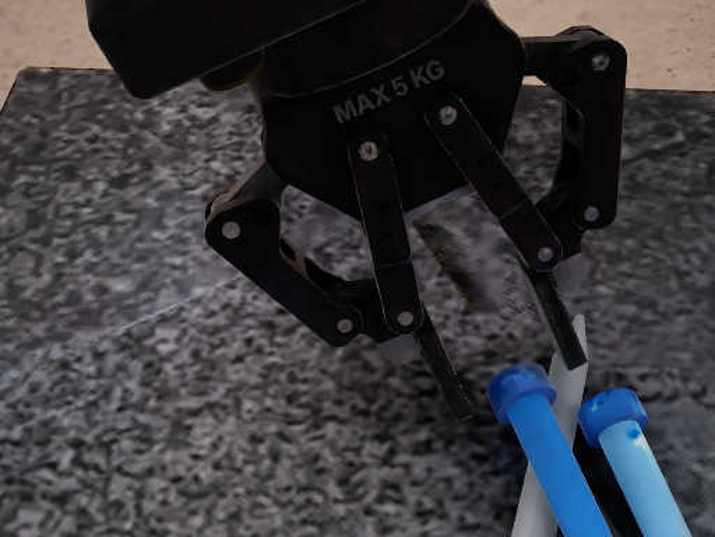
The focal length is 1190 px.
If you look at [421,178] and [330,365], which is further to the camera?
[330,365]

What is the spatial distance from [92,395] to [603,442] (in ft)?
0.616

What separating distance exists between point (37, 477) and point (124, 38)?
226 mm

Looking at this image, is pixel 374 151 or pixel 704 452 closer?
pixel 374 151

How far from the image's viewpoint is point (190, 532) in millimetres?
407

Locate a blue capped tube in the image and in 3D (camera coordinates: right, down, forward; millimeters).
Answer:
[520,403], at (54, 45, 398)

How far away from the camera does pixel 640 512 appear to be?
0.383m

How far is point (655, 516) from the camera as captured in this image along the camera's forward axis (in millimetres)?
379

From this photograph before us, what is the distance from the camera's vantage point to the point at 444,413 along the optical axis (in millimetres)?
426

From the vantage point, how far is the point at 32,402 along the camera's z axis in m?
0.445

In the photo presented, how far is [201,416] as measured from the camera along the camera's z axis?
0.435 metres

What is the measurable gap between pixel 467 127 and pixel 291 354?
13.6 cm

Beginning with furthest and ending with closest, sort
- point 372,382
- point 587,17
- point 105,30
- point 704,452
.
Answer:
point 587,17
point 372,382
point 704,452
point 105,30

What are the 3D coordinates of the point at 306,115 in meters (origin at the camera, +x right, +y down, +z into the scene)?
(-0.015, -0.045, 0.348)

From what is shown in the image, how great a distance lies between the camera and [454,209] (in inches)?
19.04

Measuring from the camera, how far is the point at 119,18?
244 mm

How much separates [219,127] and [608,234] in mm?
176

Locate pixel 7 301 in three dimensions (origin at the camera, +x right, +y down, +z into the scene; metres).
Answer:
(-0.140, 0.013, 0.476)
